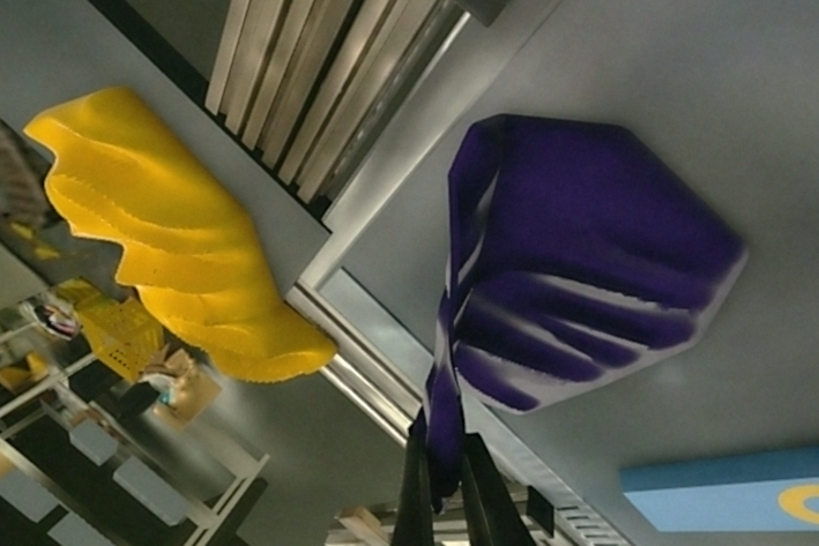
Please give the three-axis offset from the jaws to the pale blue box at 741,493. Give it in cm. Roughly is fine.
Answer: 18cm right, 9cm down and 5cm forward
